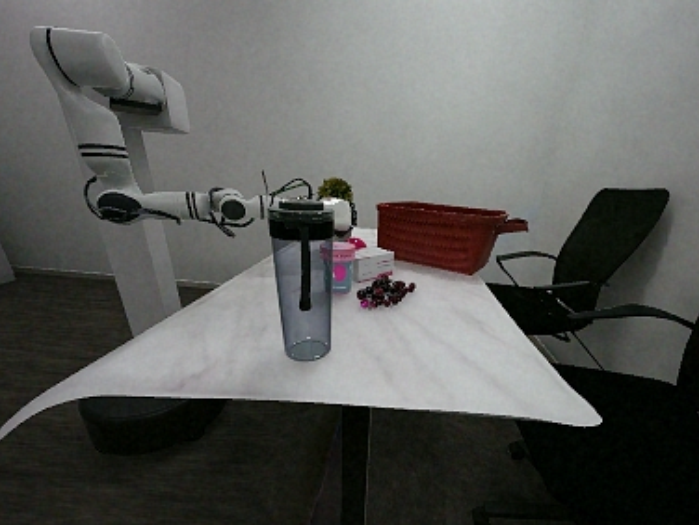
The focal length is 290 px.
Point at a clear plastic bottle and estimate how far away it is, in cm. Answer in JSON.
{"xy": [309, 270], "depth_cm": 33.9}
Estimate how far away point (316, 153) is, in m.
2.038
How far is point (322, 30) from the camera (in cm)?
177.5
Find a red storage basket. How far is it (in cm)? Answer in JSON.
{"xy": [406, 235], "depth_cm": 87.9}
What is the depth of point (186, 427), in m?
1.027
